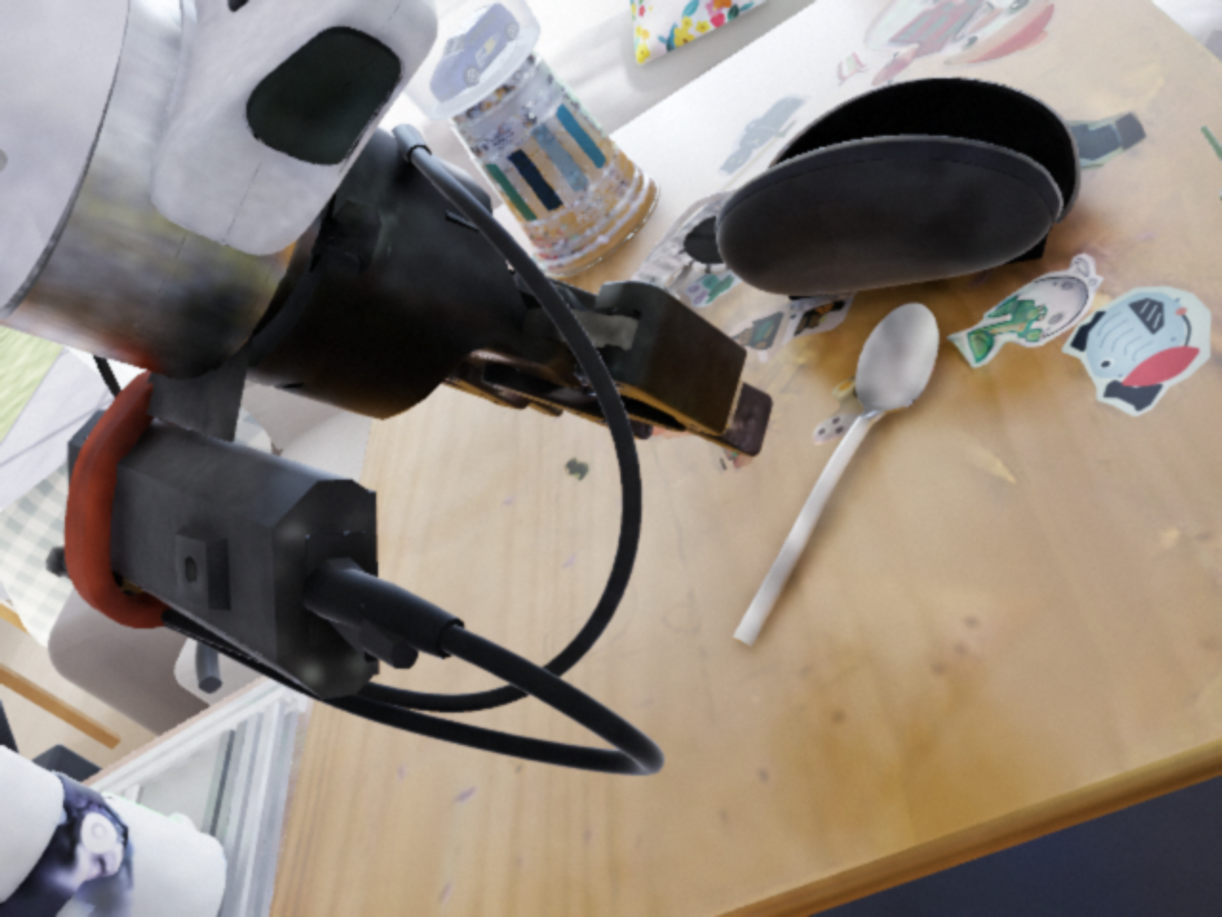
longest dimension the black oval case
close to 15.2 cm
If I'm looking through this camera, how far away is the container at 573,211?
The container at 573,211 sits about 69.0 cm away.
